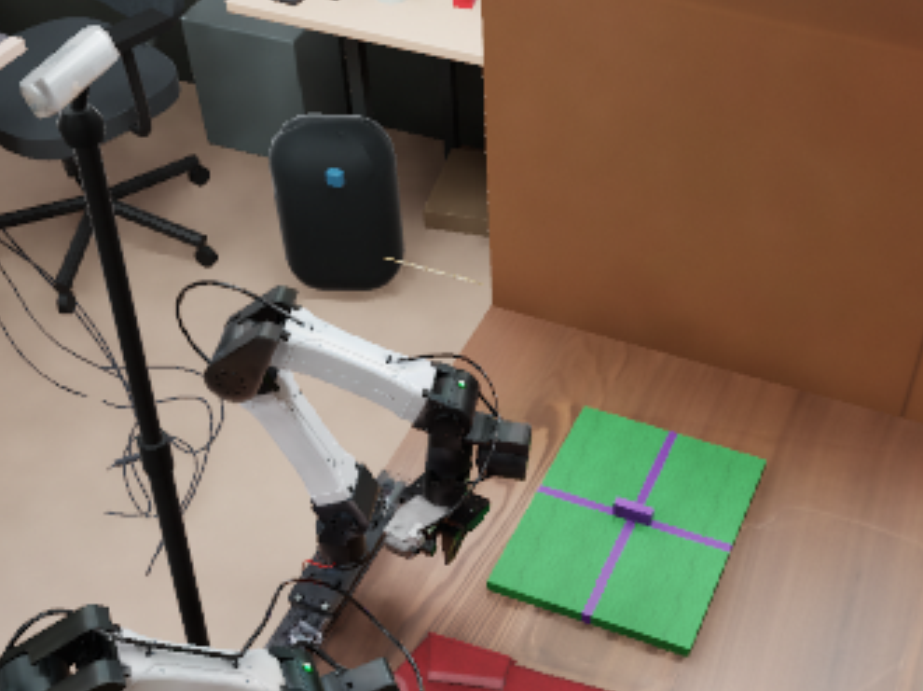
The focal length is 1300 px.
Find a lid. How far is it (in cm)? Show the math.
Location: (583, 544)
Edges: (534, 493), (727, 559)
Size in pixels = sqrt((727 - 534)**2 + (559 - 493)**2) = 204 px
Physical size ~ 29.2 cm
Depth = focal length * physical size / size in pixels = 1300 * 29.2 / 204 = 186.1 cm
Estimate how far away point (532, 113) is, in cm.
186.6
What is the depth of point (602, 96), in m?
1.804
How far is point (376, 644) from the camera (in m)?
1.708
